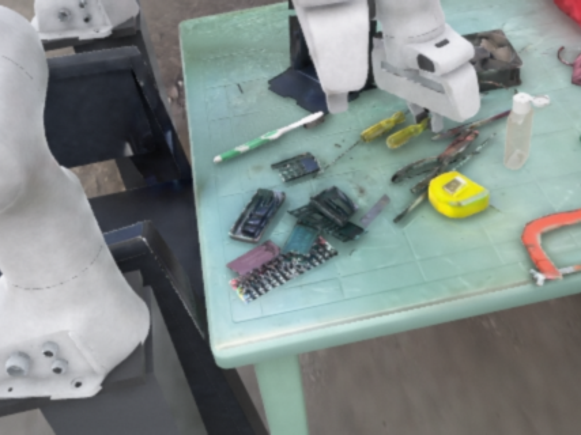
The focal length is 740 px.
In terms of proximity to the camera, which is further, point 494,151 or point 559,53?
point 559,53

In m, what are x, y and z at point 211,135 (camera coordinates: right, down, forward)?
(-0.127, -0.132, 1.193)

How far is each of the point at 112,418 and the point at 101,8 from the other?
0.865 metres

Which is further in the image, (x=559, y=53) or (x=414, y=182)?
(x=559, y=53)

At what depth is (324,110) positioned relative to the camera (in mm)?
1192

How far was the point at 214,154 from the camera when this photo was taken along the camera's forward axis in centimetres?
115.3

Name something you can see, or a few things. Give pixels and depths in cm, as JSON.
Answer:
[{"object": "checkered strip", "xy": [255, 286], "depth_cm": 93.3}, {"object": "orange hacksaw", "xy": [562, 218], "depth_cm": 94.4}, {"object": "yellow tape measure", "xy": [452, 186], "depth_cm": 97.6}, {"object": "yellow screwdriver", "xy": [392, 139], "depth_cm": 108.5}]

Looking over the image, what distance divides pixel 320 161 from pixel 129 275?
33.3 centimetres

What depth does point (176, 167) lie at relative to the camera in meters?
1.625

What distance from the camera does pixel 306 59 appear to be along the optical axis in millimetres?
1292

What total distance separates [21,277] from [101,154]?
818mm

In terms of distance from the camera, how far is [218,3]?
2.722m

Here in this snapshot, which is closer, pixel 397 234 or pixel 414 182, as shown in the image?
pixel 397 234

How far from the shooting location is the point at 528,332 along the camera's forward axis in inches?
66.64

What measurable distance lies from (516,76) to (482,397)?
0.735m

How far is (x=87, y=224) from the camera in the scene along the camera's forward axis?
772 millimetres

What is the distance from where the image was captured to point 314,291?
915 millimetres

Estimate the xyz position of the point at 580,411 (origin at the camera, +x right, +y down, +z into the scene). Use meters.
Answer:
(0.607, 0.406, 1.532)
